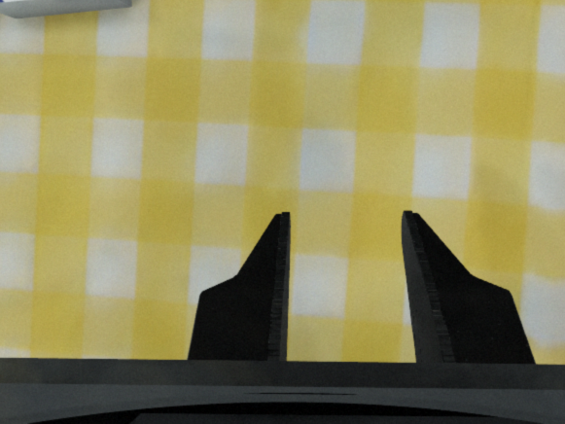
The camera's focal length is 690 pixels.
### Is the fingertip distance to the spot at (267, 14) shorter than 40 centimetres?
Yes.

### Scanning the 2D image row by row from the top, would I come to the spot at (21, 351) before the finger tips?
No.

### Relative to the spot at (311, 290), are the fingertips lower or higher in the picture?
Higher.

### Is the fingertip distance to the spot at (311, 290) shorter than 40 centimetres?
Yes.

